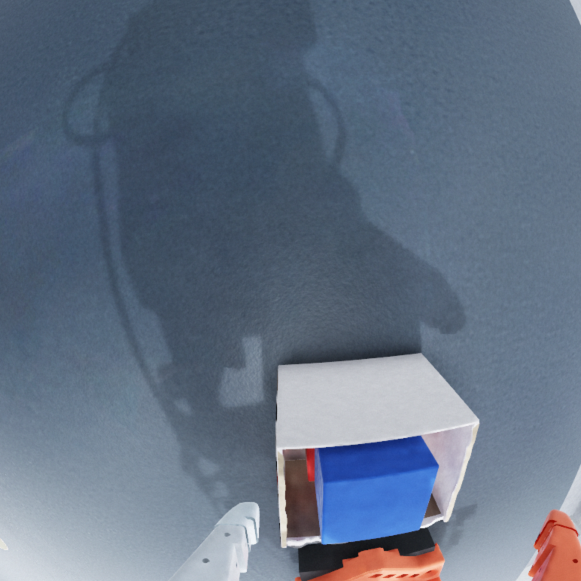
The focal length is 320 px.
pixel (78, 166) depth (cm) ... 10.8
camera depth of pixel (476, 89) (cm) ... 10.4
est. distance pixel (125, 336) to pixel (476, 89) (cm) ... 18.4
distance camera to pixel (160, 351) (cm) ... 12.4
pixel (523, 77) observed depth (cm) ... 10.1
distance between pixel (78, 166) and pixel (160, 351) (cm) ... 8.5
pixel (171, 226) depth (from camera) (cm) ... 11.4
